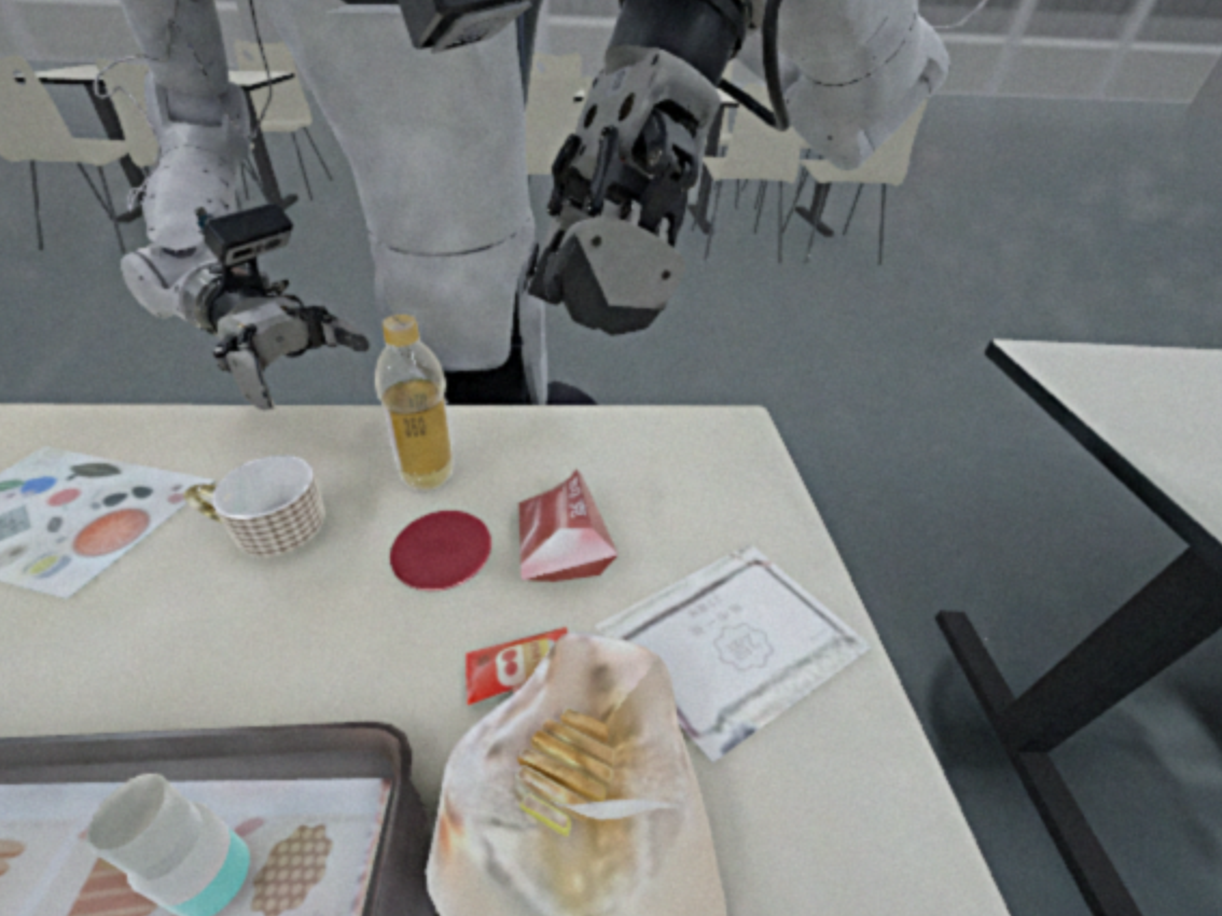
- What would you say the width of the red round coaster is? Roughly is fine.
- About 0.09 m.
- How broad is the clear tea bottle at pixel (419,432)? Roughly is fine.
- About 0.05 m.
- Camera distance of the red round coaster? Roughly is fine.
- About 0.48 m.
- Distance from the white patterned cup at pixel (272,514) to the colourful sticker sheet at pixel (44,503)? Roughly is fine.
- About 0.28 m.
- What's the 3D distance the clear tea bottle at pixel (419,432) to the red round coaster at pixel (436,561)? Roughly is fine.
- About 0.12 m.
